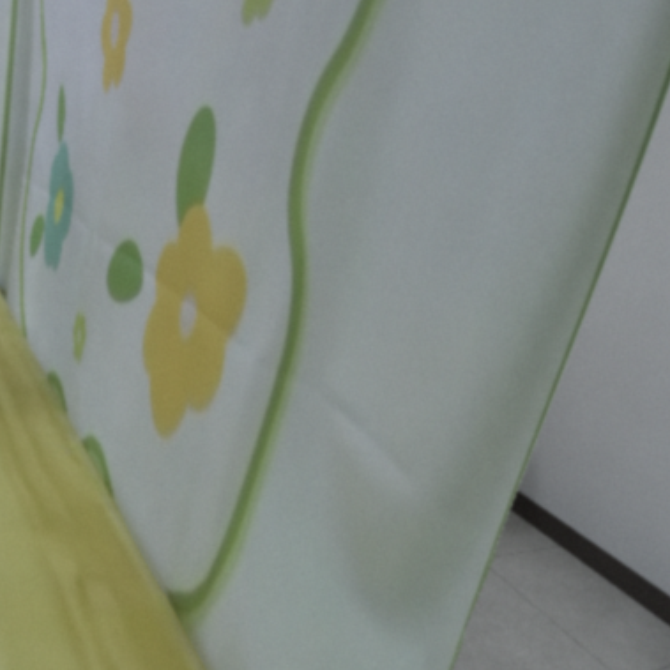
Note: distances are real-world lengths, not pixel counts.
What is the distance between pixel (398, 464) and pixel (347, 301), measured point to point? Straight line: 78 mm.
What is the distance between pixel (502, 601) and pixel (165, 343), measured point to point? Straight line: 1650 mm.
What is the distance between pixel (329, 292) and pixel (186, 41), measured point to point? Straight line: 242 mm.
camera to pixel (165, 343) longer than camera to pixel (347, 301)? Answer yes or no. yes
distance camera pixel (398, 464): Around 271 mm.
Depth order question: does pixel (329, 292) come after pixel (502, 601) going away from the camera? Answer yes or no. no
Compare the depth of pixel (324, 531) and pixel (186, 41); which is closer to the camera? Going with pixel (324, 531).
